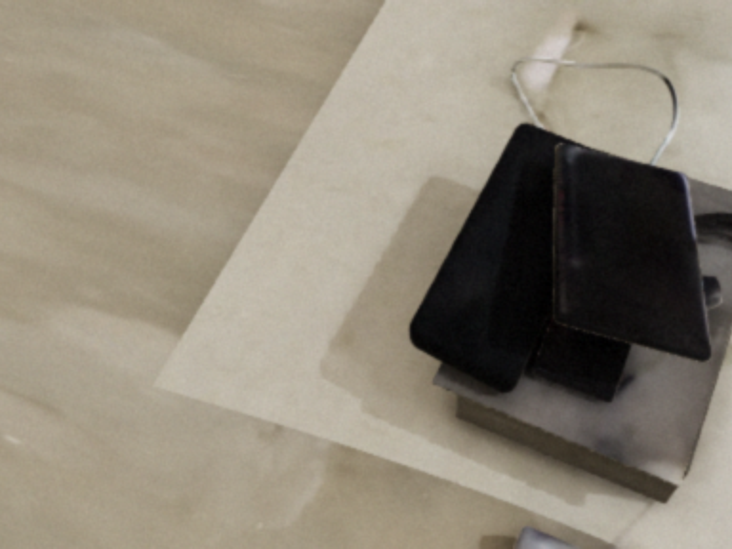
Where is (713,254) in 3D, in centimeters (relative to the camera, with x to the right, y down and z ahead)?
(23.4, -1.3, 56.5)

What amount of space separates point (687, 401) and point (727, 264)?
0.108 meters

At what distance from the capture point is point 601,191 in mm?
531

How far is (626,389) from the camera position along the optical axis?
0.517 m

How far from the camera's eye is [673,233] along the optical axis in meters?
0.513

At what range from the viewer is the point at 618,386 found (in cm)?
50.6

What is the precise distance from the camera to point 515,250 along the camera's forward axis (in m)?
0.548

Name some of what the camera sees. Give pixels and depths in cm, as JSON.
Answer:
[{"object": "phone", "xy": [639, 237], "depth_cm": 50.9}]

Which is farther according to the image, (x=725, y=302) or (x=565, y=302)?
(x=725, y=302)

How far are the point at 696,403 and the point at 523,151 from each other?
0.205 m

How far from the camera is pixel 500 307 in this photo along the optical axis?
1.724 ft

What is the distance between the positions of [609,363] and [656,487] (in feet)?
0.280

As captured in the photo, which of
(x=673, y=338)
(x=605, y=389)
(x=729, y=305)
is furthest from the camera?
(x=729, y=305)

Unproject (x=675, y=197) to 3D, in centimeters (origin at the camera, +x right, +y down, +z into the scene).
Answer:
(19.7, -4.9, 53.4)

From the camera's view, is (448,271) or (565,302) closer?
(565,302)

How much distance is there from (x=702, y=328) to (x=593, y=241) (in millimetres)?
80

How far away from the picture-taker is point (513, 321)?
1.704ft

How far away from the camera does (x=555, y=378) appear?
51.4 centimetres
